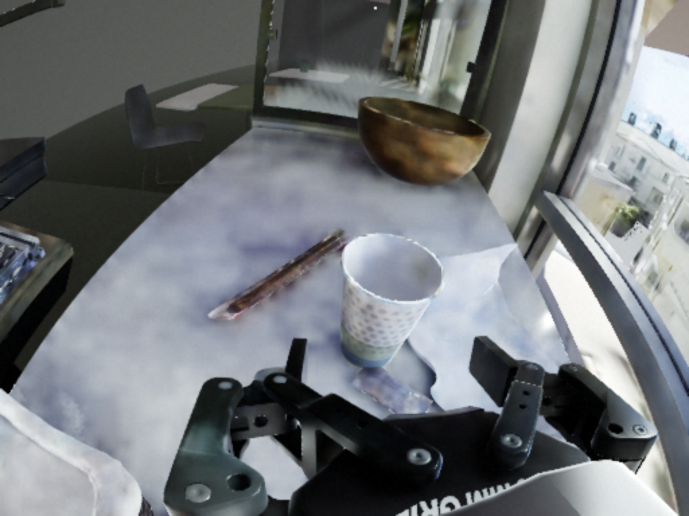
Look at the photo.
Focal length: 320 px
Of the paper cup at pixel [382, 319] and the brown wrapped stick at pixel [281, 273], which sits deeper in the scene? brown wrapped stick
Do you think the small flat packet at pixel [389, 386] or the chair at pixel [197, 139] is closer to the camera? small flat packet
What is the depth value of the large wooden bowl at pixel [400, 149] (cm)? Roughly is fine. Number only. 58
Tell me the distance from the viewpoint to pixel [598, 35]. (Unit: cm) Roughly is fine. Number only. 41
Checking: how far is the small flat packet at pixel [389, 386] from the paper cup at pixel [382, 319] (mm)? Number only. 87
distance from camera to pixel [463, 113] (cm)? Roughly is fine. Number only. 82
